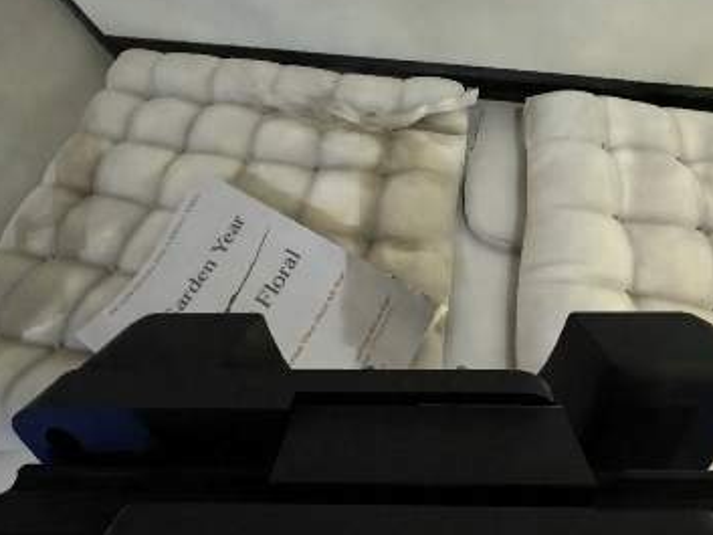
Operator: What's the camera's distance to pixel (308, 97)?
Robot: 310 millimeters.
Operator: What's the camera's distance to pixel (643, 202)?
Robot: 228 millimeters.
Operator: What's the distance from my viewpoint to pixel (63, 489)?
Robot: 42 millimeters.
